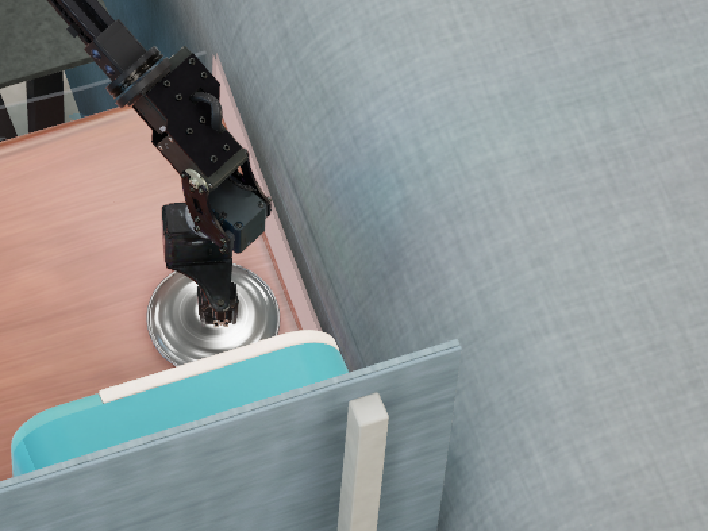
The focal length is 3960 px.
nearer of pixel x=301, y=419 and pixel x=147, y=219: pixel x=301, y=419
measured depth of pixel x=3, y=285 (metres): 2.8
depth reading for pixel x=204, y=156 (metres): 2.6
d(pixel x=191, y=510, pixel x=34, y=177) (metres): 0.4
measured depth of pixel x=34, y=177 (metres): 2.8
